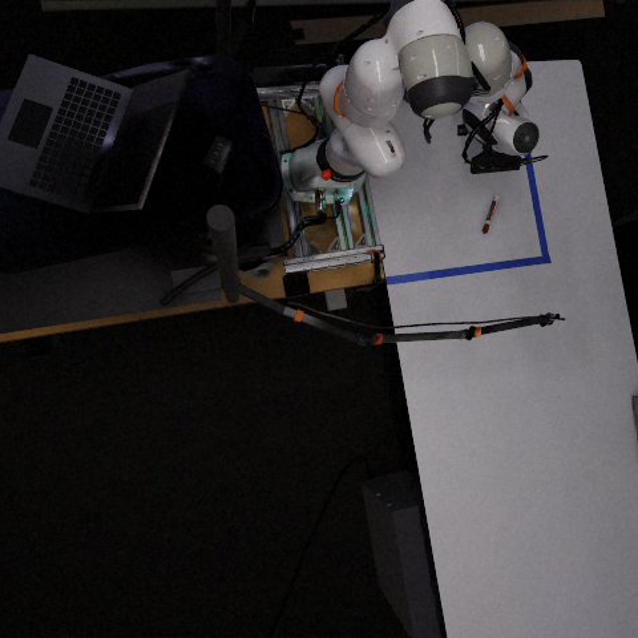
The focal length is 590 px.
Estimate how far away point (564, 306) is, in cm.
181.1
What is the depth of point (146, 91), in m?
1.280
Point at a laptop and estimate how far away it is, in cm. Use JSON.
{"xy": [71, 114], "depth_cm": 129.4}
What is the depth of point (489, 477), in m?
1.705
